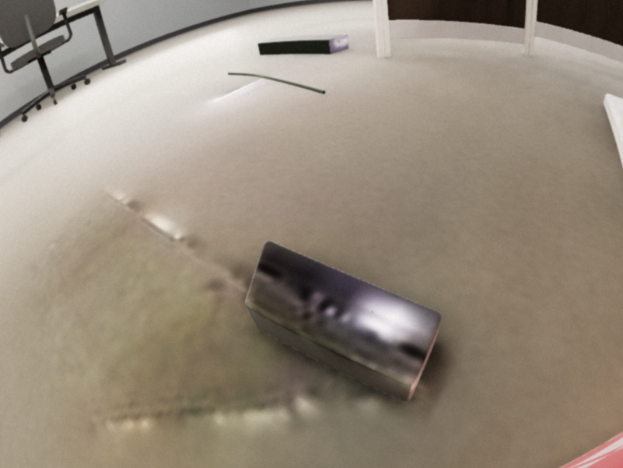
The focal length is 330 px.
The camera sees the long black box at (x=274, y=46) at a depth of 96.7 cm.
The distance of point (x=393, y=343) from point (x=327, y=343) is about 3.6 cm.
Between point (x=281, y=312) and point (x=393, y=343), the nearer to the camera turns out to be point (x=393, y=343).
